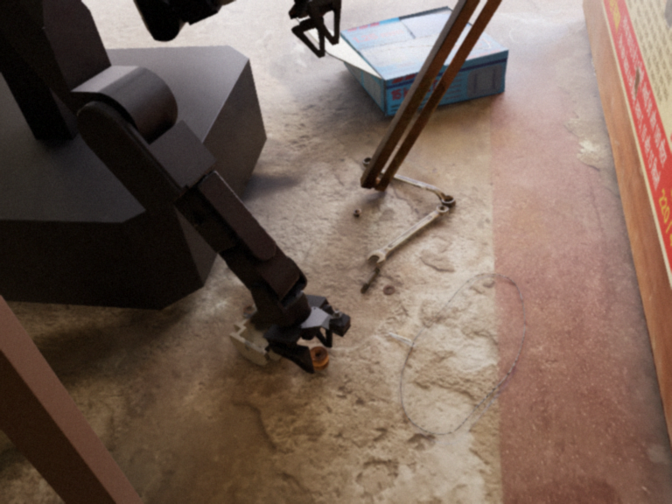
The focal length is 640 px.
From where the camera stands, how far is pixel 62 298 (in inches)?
46.21

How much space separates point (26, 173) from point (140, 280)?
0.291 meters

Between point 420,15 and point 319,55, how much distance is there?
25.19 inches

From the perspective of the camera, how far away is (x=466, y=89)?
159.9 cm

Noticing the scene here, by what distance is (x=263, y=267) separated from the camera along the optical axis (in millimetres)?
932

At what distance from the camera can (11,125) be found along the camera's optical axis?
127.2 cm

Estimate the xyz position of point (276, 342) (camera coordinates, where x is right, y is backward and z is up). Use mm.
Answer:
(-94, -1012, -144)

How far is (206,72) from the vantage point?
1.344 meters

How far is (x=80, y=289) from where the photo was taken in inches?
45.00

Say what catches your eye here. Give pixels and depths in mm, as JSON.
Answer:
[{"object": "long brown channel bar", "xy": [384, 147], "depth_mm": 1284}, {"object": "silver combination wrench", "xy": [442, 213], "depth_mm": 1301}]

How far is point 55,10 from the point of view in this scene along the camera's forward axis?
80.7 centimetres

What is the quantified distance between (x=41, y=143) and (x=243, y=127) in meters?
0.396

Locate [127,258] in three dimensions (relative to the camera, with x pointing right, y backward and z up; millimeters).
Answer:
(-348, -1061, -11)

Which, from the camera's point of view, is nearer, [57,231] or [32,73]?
[57,231]

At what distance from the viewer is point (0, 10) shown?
0.805 meters

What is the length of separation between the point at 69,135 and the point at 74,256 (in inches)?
10.37

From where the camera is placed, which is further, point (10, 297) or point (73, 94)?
point (10, 297)

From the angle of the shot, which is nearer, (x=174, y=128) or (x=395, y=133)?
(x=174, y=128)
